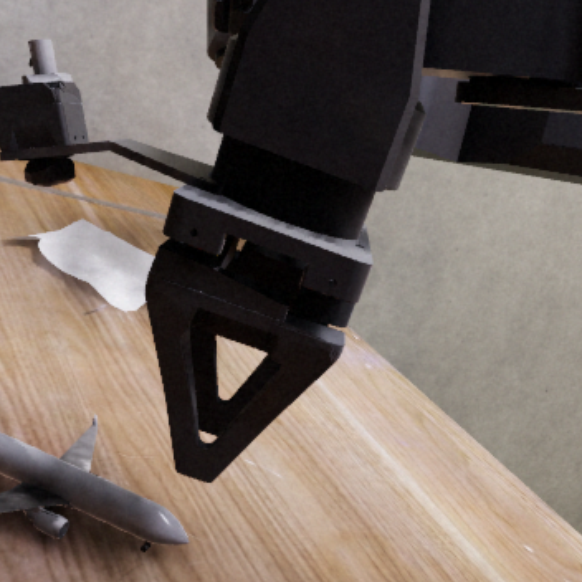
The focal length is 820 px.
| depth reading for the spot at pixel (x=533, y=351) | 1.664 m |
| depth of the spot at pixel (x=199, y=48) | 1.219 m |
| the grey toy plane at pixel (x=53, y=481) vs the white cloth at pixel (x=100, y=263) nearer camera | the grey toy plane |
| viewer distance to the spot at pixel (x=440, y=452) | 0.588 m |
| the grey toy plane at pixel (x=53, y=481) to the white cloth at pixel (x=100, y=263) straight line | 0.407 m |
